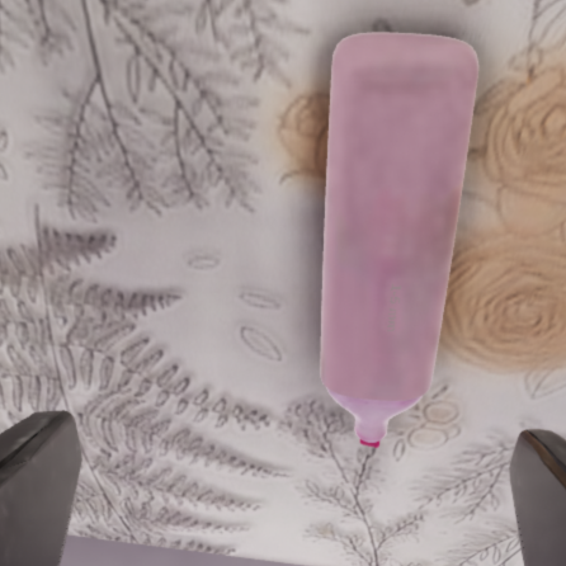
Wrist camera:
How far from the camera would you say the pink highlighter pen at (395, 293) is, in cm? 17.7
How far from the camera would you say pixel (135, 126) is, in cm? 17.6
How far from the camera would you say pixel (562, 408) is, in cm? 21.9
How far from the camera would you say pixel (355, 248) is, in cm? 17.1
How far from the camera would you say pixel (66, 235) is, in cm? 19.6
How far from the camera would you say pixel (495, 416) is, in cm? 22.4
